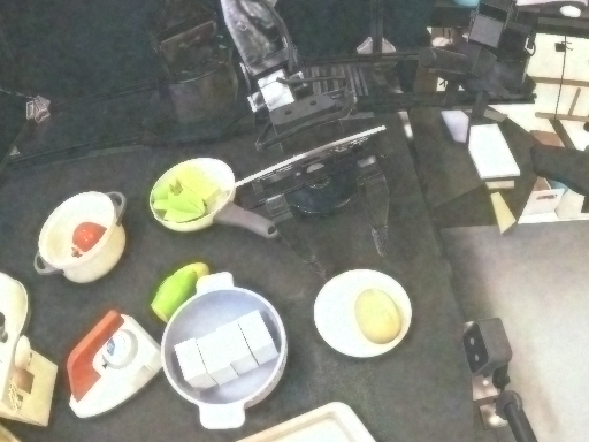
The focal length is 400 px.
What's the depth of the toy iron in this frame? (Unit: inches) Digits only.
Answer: 13.3
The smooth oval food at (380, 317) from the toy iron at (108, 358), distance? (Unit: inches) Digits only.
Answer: 10.9
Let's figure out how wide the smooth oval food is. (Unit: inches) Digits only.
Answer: 1.6
